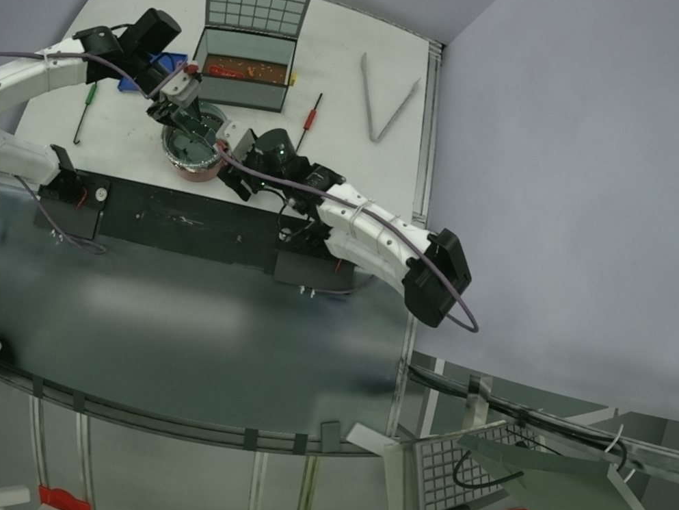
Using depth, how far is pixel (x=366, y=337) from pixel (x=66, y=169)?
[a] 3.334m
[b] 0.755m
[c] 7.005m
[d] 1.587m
[b] 0.755m
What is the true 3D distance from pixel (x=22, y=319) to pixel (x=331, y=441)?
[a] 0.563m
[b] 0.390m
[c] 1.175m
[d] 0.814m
[d] 0.814m
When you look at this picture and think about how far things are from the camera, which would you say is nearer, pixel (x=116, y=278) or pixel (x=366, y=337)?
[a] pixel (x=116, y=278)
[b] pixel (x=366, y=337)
[a] pixel (x=116, y=278)
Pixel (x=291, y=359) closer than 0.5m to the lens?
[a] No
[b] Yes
[a] No
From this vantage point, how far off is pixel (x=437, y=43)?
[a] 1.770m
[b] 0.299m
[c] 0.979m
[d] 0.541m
[c] 0.979m
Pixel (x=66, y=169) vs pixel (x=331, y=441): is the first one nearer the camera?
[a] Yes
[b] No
[a] Yes
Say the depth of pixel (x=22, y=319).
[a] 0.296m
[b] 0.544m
[b] 0.544m
